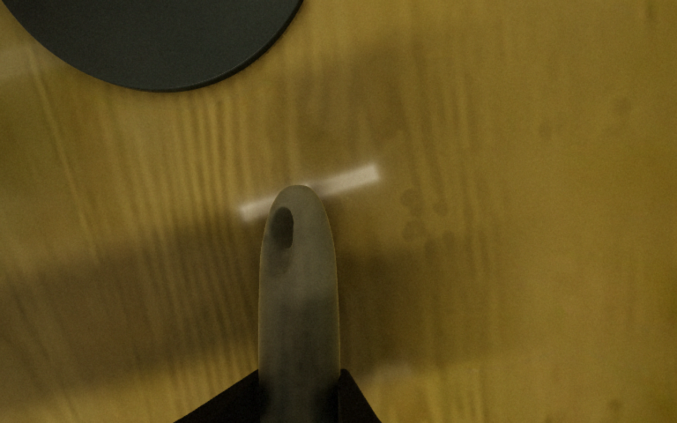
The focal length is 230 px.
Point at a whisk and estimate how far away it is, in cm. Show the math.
Position in the image: (304, 311)
Endpoints: (258, 304), (338, 304)
Size in the image = 338 − 258 = 80 px
Real size ≈ 2.4 cm
Distance from the camera = focal length × real size ÷ size in the image = 230 × 2.4 ÷ 80 = 6.9 cm
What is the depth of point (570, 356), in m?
0.12
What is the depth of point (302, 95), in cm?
10.3
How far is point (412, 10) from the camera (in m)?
0.10
